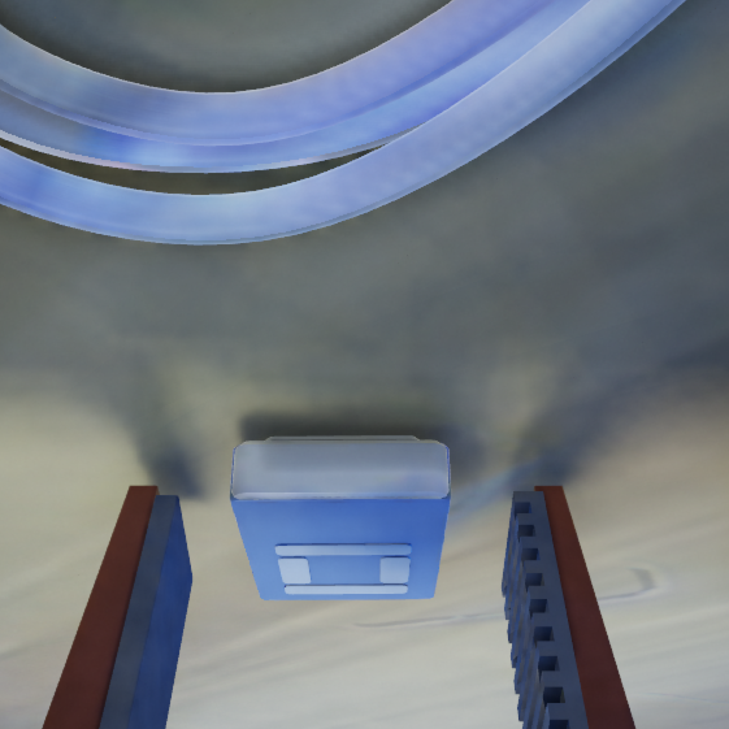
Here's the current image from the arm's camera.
the point at x=565, y=89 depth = 6.2cm.
the white coiled cable seen at x=469, y=46 z-depth = 6.4cm.
viewer distance to the point at x=354, y=559 = 13.8cm.
farther from camera (the small blue box seen at x=376, y=493 vs the point at x=363, y=133) = The small blue box seen at x=376, y=493.
range to the point at x=342, y=82 = 6.9cm.
depth of the point at x=385, y=89 = 6.8cm.
